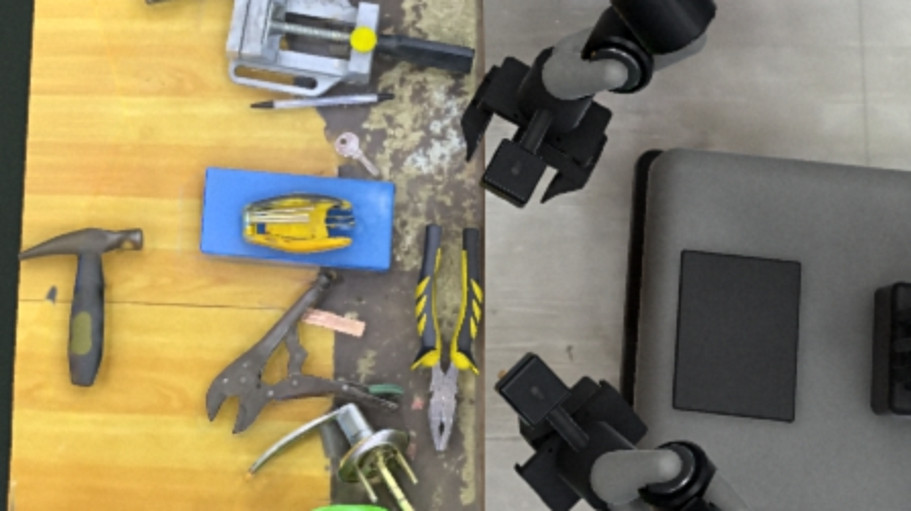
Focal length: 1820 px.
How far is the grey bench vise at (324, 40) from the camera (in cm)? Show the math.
Physical size ≈ 22.5 cm
Endpoints: (230, 23), (470, 67)
Size in pixels = √((470 - 230)² + (67 - 23)²) = 244 px
Depth = focal length · physical size / size in pixels = 1820 · 22.5 / 244 = 167.8 cm
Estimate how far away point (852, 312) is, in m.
2.277
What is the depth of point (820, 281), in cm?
228.7
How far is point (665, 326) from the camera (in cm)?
228.6
